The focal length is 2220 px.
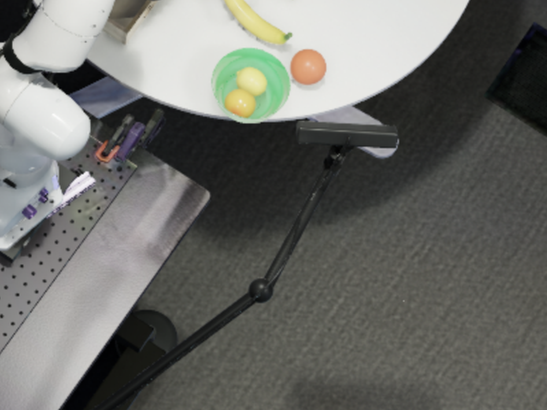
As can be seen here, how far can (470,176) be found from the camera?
5.186 meters

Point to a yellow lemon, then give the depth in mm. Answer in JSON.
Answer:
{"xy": [255, 78], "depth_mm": 4322}

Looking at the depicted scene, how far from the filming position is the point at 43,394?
13.326 feet

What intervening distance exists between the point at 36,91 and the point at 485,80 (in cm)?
174.1

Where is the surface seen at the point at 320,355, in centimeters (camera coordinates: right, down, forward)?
(10.4, 33.8, 498.0)

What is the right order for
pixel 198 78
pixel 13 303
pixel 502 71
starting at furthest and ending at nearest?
pixel 502 71
pixel 198 78
pixel 13 303

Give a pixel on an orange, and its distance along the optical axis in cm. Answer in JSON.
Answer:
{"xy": [314, 67], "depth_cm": 433.6}

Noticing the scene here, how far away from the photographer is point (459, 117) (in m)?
5.237

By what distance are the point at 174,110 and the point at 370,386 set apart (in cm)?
78.6

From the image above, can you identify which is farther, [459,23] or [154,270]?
[459,23]

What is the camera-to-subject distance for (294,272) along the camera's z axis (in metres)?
5.044

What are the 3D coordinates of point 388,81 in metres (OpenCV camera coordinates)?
(0.229, -0.245, 4.420)

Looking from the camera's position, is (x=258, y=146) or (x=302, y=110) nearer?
(x=302, y=110)

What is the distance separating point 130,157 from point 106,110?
0.862 metres

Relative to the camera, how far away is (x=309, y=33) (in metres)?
4.435

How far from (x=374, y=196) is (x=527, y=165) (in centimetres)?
37.8

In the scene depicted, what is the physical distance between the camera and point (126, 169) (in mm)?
4229

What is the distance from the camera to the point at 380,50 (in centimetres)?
444.3

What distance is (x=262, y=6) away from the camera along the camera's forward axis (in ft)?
14.576

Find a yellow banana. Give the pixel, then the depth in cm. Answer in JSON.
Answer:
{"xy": [247, 18], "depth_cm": 438.8}
